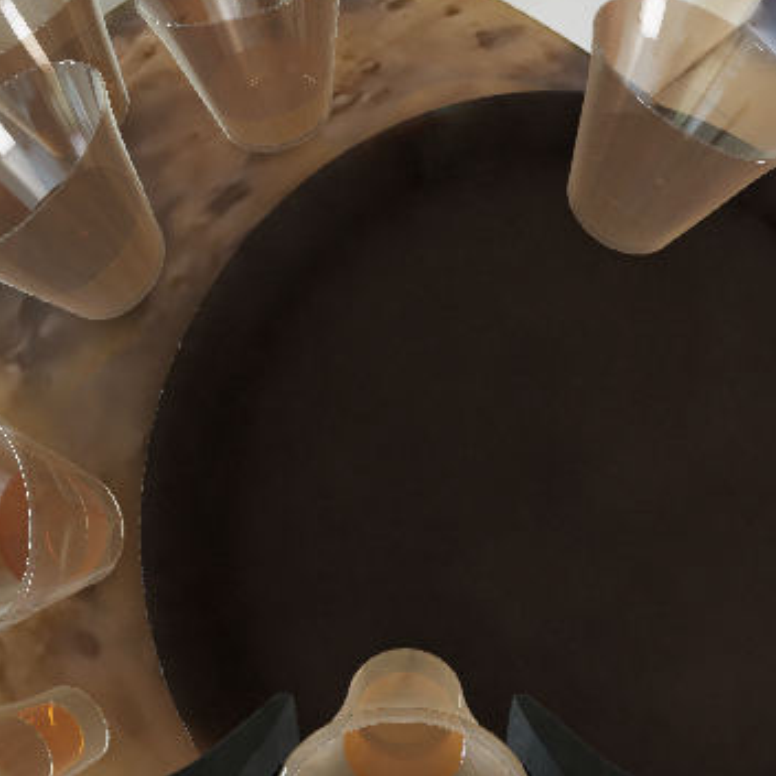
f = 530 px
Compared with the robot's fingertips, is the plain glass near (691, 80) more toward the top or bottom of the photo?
The plain glass near (691, 80) is nearer the top of the photo than the robot's fingertips.

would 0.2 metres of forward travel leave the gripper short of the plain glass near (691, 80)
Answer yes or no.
No.

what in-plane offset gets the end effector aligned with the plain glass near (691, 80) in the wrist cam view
Slide 0.111 metres right and 0.171 metres up.

